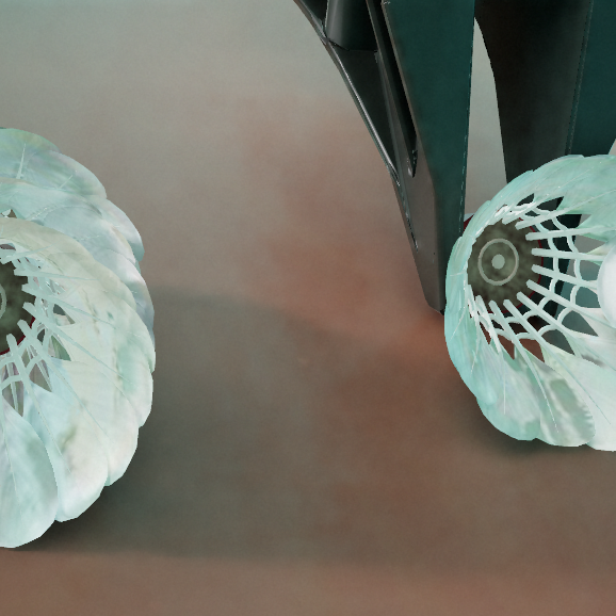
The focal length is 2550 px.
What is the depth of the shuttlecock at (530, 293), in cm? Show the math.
Real size ≈ 5.7 cm
Edge pixels: (530, 170), (530, 440)
Size in pixels = 440 - 170 = 270 px
Distance = focal length × real size / size in pixels = 2550 × 5.7 / 270 = 53.8 cm
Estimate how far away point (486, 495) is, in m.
0.519
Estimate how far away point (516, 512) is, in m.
0.515
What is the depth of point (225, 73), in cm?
70.4
